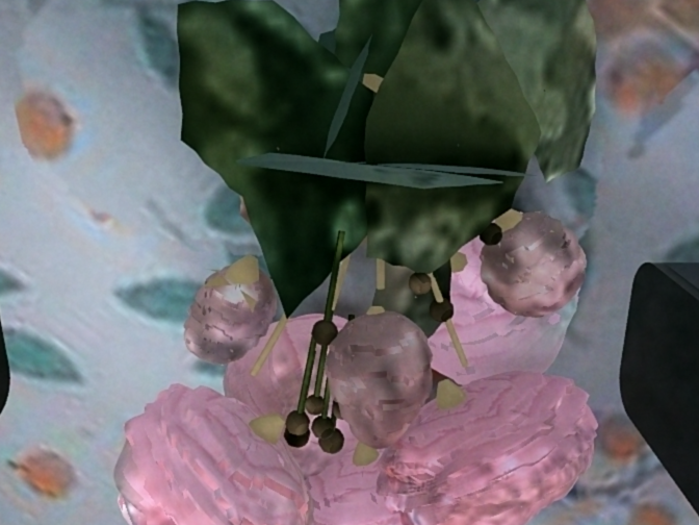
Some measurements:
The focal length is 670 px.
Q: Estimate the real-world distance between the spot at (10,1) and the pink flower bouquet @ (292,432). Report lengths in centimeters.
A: 17.8 cm.
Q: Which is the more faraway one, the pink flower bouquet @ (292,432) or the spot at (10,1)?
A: The spot at (10,1).
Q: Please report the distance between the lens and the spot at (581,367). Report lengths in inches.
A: 10.3 in.
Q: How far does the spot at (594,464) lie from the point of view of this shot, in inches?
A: 10.7 in.
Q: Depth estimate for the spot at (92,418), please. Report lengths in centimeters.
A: 28.1 cm.
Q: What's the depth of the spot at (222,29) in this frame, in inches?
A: 5.9 in.
